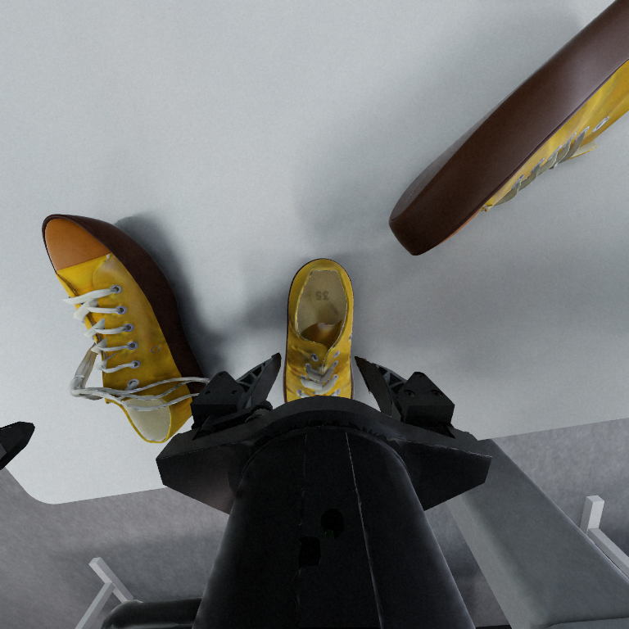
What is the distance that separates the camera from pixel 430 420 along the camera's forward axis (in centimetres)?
10.3

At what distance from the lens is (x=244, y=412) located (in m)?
0.10

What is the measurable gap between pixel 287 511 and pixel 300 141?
249mm

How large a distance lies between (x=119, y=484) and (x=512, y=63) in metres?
0.69

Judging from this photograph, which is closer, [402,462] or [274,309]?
[402,462]

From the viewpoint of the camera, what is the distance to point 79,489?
12.31 inches

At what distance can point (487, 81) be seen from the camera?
16.6cm

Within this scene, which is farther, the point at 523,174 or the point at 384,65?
the point at 384,65

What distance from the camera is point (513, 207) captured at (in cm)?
19.1

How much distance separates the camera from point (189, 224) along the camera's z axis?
202 mm

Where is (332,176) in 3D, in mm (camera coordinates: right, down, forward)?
(17, -134, 188)

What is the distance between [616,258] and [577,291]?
0.04 m

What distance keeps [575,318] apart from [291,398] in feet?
1.10

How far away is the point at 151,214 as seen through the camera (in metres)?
0.20

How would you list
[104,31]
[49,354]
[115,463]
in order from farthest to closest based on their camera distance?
[115,463] > [49,354] > [104,31]

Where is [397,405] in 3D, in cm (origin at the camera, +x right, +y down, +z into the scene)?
(4.8, 5.3, 11.2)

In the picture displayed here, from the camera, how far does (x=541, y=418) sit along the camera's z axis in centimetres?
25.7
